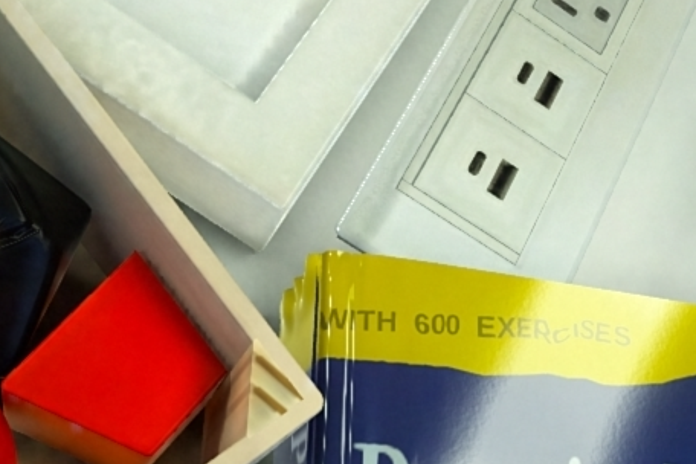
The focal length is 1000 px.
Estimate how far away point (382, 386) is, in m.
0.219
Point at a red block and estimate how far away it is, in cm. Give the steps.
Pixel: (96, 376)
Opposite edges: (59, 326), (173, 440)
Apparent size = sqrt((173 - 59)^2 + (440 - 326)^2) = 161 px
Actual size ≈ 3.3 cm
Distance from the camera = focal length * actual size / apparent size = 1000 * 3.3 / 161 = 20.5 cm
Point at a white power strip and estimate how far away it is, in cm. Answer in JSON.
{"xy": [525, 121], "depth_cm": 30.8}
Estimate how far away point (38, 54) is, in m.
0.198
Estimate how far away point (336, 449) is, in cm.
21.2
